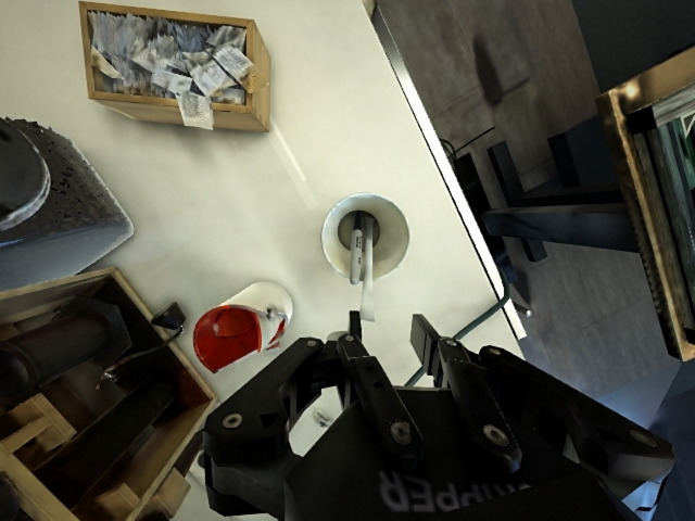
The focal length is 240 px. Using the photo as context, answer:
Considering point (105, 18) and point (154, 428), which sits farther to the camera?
point (154, 428)

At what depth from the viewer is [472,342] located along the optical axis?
0.38 metres

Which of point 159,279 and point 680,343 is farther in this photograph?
point 680,343

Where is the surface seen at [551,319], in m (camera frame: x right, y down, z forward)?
(1.117, 0.325, 1.309)

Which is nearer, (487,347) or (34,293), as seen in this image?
(487,347)

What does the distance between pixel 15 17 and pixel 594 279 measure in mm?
2023

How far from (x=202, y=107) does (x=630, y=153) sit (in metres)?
0.72

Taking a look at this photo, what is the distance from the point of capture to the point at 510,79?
3.588 ft

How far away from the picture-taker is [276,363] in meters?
0.10

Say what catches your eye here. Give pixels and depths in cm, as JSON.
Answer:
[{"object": "long dark cylinder", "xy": [64, 467], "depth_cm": 23.4}, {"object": "long white strip", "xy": [369, 315], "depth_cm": 20.2}]

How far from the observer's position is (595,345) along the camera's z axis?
4.403 feet

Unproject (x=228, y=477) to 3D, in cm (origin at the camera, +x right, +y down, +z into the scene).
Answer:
(-3.3, 6.0, 6.6)

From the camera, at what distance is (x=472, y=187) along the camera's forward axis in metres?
1.08

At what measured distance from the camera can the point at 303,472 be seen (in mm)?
61

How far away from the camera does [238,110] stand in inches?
10.31

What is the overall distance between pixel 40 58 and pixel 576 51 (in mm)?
1758

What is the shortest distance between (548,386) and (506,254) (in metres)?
1.25

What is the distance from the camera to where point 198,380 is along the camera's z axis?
0.38 meters
